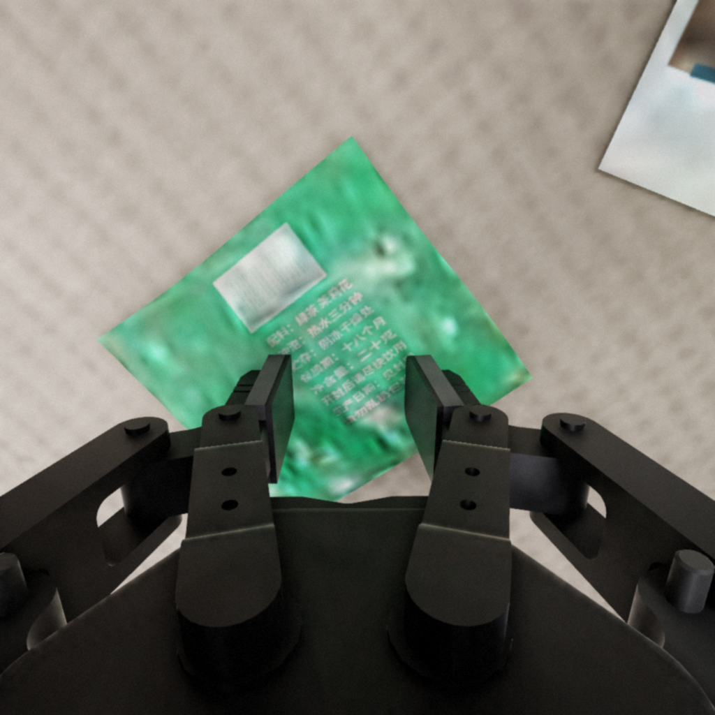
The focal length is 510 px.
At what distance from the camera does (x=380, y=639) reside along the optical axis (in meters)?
0.062

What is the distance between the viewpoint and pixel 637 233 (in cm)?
14.7

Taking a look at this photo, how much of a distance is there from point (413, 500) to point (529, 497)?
3.6 centimetres

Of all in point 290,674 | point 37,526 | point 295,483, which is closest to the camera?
point 290,674

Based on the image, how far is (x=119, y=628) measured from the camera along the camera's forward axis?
0.209 feet

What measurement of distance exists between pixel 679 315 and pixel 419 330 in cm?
7.9

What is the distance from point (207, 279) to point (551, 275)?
0.333ft

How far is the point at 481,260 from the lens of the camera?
150mm

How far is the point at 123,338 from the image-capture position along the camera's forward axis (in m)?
0.158

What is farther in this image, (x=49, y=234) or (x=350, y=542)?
(x=49, y=234)

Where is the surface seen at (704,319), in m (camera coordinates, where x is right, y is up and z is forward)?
(0.105, 0.012, 0.156)

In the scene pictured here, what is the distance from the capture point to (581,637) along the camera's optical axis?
2.46 inches

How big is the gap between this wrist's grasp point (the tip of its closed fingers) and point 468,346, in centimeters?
3.8

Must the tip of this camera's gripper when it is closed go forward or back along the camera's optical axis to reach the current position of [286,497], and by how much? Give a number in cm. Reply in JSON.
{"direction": "back", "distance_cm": 6.4}

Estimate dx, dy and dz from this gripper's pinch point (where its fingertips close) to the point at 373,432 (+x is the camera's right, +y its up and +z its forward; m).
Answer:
(0.007, -0.014, 0.011)

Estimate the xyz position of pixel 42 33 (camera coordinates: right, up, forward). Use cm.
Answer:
(-8.0, 8.2, 13.0)

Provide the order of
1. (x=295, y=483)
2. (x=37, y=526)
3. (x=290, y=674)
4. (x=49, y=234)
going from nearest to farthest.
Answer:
(x=290, y=674) < (x=37, y=526) < (x=49, y=234) < (x=295, y=483)

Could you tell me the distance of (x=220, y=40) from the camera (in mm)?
131

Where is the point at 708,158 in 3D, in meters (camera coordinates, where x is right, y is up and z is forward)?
(0.094, 0.053, 0.138)

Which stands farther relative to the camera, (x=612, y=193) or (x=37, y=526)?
(x=612, y=193)

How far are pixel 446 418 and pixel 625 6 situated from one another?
111mm

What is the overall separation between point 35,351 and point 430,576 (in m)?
0.152

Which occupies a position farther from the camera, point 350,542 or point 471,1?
point 471,1

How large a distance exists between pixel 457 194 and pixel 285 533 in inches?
4.11

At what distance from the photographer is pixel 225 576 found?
0.198 ft

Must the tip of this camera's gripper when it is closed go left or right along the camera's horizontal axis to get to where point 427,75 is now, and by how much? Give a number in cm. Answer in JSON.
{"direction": "right", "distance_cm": 2.0}

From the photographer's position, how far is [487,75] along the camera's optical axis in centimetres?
13.3
